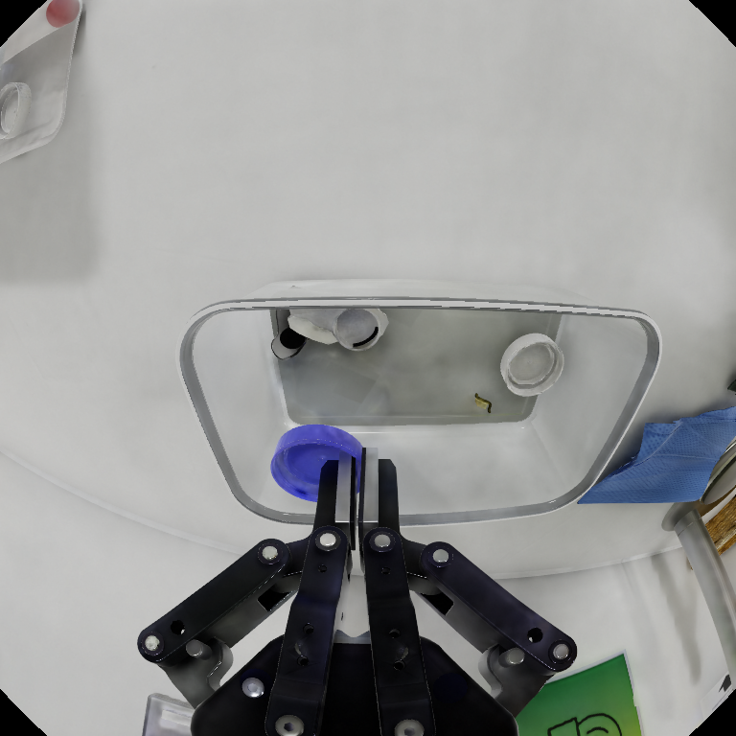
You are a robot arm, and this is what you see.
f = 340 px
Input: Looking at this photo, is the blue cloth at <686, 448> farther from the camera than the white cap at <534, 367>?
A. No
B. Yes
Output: B. Yes
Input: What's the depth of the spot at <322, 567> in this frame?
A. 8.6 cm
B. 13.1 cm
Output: A. 8.6 cm
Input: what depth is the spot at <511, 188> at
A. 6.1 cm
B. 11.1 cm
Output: B. 11.1 cm
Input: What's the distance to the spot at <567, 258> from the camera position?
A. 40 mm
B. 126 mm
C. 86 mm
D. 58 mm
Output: B. 126 mm
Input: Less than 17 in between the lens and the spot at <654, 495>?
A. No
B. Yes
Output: B. Yes
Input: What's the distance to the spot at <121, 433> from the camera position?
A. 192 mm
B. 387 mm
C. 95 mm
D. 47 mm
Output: A. 192 mm
